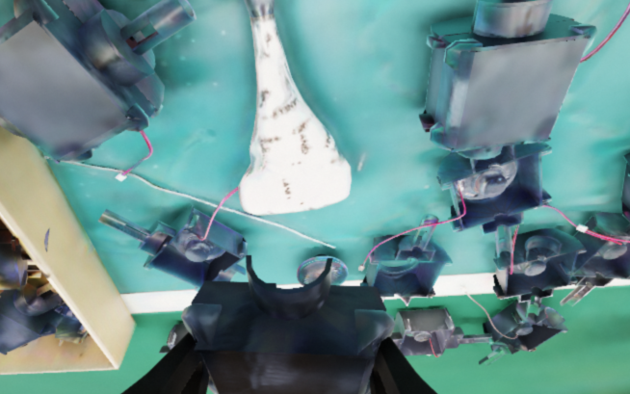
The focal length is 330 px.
Tell me the distance from the viewpoint to the dark housing near (25,79). (in cm) -> Roughly 15.1 centimeters
Give the depth of the open black housing near (492,205) relative to the camera. (in cm) -> Roughly 26.7 centimeters
How far is the point at (319,234) from me, looking through this camera? (in cm) -> Roughly 30.5 centimeters
I want to know how far the open black housing near (492,205) is from the dark housing near (25,79). (in cm) -> Roughly 30.3 centimeters
